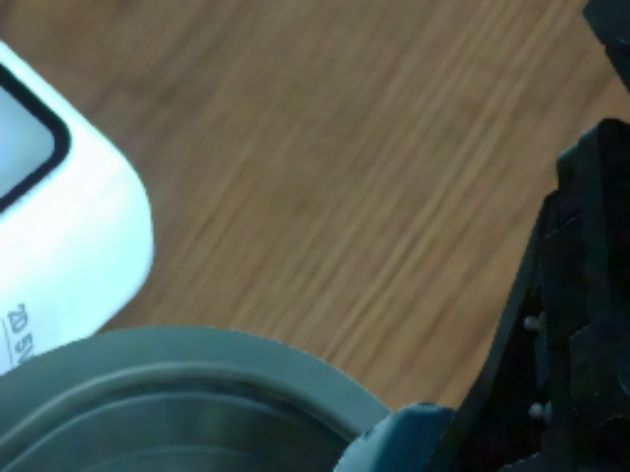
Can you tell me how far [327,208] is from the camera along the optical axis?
1414mm

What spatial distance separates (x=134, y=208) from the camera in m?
1.36

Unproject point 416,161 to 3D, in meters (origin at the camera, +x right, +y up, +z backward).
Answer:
(0.038, 0.028, -1.430)

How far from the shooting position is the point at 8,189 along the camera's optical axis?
1.35 metres

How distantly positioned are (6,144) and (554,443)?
0.65 m

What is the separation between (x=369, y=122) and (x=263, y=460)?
0.45 metres

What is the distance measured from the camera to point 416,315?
54.22 inches

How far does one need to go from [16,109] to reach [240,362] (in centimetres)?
38.2

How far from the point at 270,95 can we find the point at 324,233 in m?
0.08

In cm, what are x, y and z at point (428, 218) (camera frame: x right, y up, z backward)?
(4.3, 0.6, -141.0)

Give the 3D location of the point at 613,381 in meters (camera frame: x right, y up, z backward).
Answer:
(0.056, -0.027, -0.709)

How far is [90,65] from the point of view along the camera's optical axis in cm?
146.8

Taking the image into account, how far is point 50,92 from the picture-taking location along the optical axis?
135.8cm

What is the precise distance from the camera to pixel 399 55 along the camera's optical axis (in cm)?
146.9

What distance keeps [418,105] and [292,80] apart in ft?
0.17

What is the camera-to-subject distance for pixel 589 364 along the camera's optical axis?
717 millimetres

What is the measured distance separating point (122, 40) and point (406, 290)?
0.17 metres

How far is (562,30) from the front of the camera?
147.6cm
